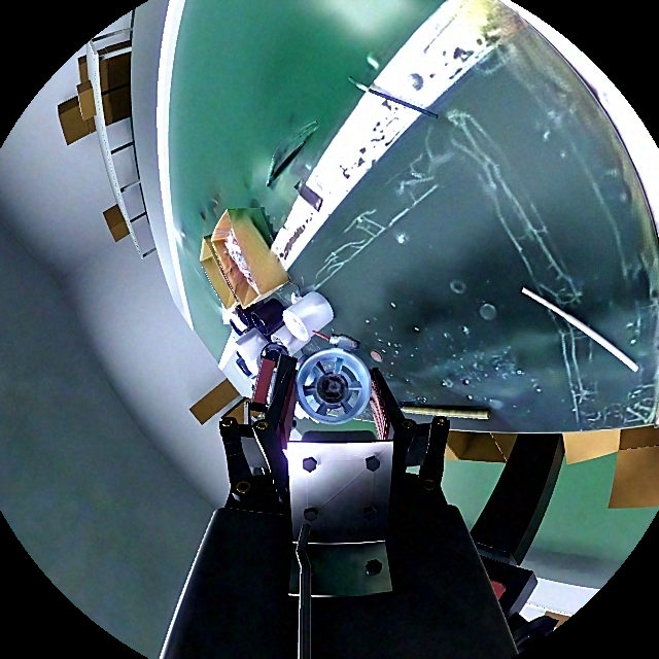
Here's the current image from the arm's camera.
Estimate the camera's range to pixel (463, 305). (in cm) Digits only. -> 22.6
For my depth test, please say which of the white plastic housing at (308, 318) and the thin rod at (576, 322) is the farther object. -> white plastic housing
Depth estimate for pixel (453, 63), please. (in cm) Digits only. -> 9.5
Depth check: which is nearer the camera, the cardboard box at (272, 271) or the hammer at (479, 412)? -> hammer
